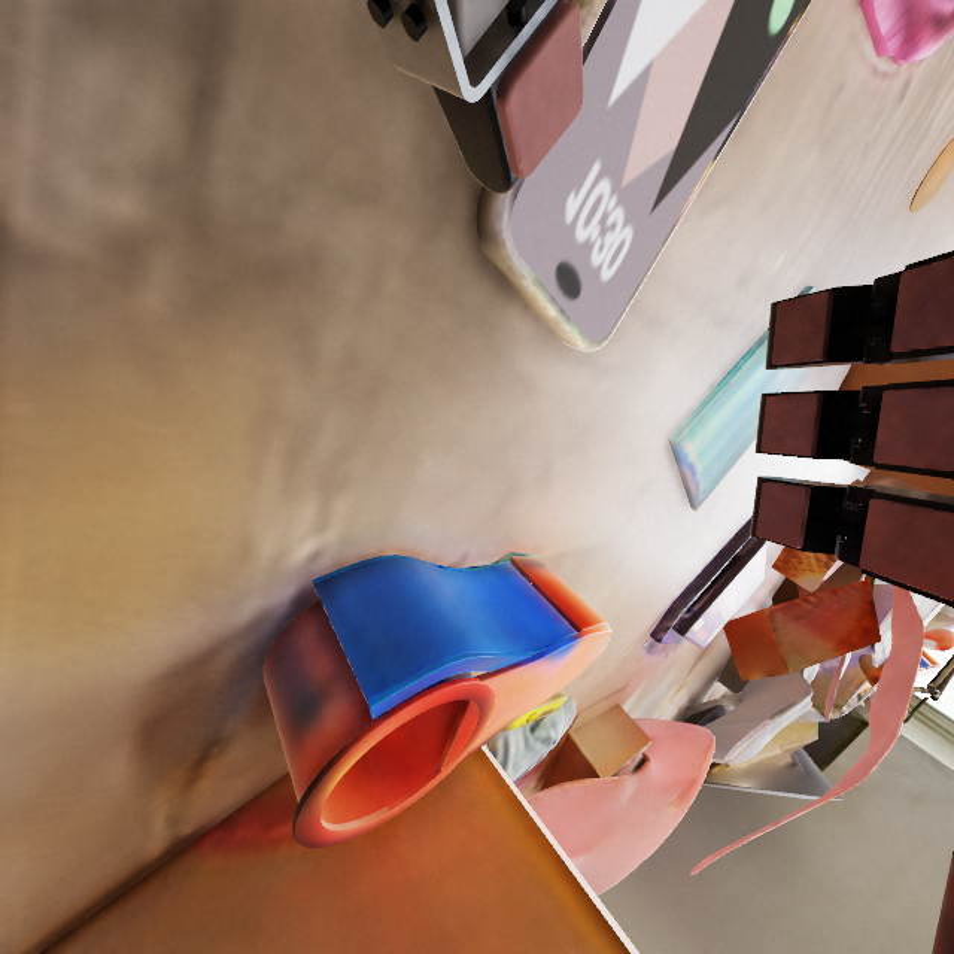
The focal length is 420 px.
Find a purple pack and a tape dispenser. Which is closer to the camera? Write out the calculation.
Purple pack: pixel (698, 631), depth ≈ 55.3 cm
Tape dispenser: pixel (365, 690), depth ≈ 13.3 cm
Comparison: 13.3 < 55.3
Closer to the camera: tape dispenser
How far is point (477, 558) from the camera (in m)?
0.229
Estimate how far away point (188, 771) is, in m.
0.186
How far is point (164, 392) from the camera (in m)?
0.109
